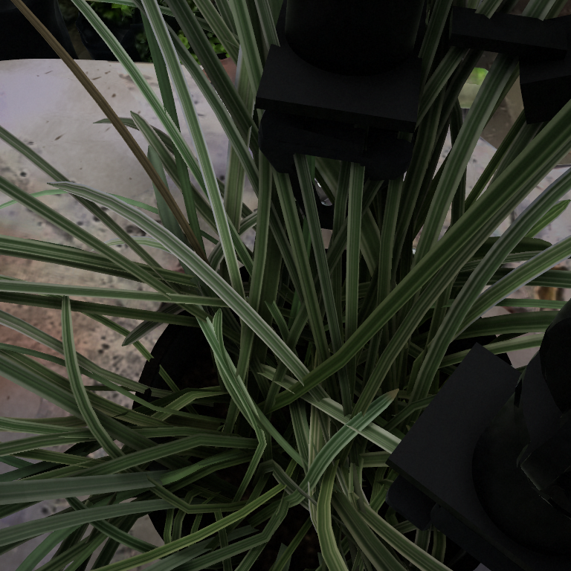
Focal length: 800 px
What's the depth to point <271, 175>?
It's 386mm away.

How far is point <374, 243> from me, looking through this camera?
That's 409mm.

Guess how far the brown dry leaf near <33, 21> is from the lens.
Close to 351mm.

How far does the green leaf near <65, 491> lie from the point of view of this shot?
339mm.

Depth of point <366, 75> from the viewer?
That's 332mm.

Which is closer to the camera if you compare point <25, 528> and point <186, 421>?
Point <25, 528> is the nearer one.

please estimate depth for point <422, 546>
It's roughly 361mm from the lens.

Looking at this photo, what's the depth of point <175, 82>?
About 393mm.

